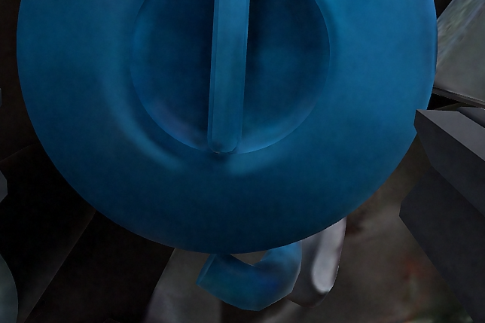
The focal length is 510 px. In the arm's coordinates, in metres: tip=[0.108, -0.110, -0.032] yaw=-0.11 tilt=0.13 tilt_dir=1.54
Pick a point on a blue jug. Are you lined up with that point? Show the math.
Blue jug: pixel (248, 281)
Spot straight below the gripper: (209, 102)
Offset right in the picture ~ 0.016 m
Offset up in the picture ~ -0.065 m
Picture right, in the arm's axes = (cos(yaw), sin(yaw)) = (cos(-0.11), sin(-0.11)) = (0.994, -0.110)
Picture up, in the arm's axes = (-sin(yaw), cos(yaw)) = (0.110, 0.994)
Move = offset right * picture right + offset up * picture up = 0.016 * (0.994, -0.110) + (-0.065) * (0.110, 0.994) = (0.009, -0.066) m
New position = tip + move = (0.108, -0.110) + (0.009, -0.066) = (0.117, -0.176) m
Length of the move = sqrt(0.009**2 + (-0.066)**2) = 0.067 m
Lined up (within 0.02 m)? 0.067 >= 0.02, so no
